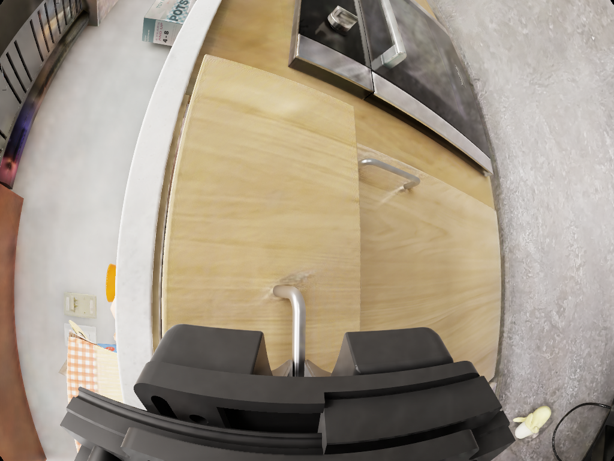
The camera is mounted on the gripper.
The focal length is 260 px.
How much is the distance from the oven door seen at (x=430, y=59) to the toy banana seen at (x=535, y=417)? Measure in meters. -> around 0.977 m
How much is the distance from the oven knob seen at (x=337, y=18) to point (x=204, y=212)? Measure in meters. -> around 0.344 m
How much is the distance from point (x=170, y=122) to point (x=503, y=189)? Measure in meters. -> around 0.859 m
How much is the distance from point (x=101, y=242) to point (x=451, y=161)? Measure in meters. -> around 0.935 m
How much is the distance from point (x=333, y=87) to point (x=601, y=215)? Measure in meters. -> around 0.747 m
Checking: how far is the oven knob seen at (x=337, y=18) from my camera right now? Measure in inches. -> around 11.5 in
